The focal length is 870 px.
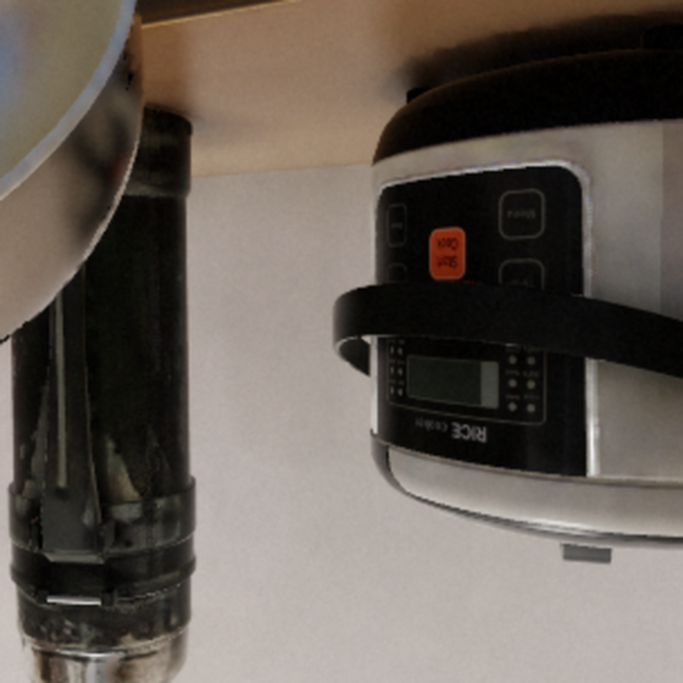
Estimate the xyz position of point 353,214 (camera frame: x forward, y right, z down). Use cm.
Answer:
(73.9, 0.7, -10.7)

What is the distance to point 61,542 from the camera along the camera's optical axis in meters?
0.441

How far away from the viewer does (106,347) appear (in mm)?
459

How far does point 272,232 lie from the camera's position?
0.764 meters

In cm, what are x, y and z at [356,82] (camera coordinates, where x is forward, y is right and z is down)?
(43.2, 0.5, -12.8)

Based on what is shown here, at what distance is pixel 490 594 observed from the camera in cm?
72.0

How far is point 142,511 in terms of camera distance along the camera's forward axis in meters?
0.471

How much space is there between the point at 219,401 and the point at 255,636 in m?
0.216

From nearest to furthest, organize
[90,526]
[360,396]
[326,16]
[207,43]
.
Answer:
[326,16] < [207,43] < [90,526] < [360,396]

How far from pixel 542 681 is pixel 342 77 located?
50.8 cm

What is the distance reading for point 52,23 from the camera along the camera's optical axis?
0.173 m

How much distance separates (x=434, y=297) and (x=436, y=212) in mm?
43

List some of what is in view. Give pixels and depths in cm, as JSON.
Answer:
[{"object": "rice cooker", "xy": [639, 362], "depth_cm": 32.7}]

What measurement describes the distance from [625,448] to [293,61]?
0.211 m

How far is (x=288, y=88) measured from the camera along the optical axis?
0.440 m

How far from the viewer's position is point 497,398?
14.36 inches

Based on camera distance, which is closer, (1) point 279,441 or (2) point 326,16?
(2) point 326,16

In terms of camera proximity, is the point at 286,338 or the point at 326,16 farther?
the point at 286,338
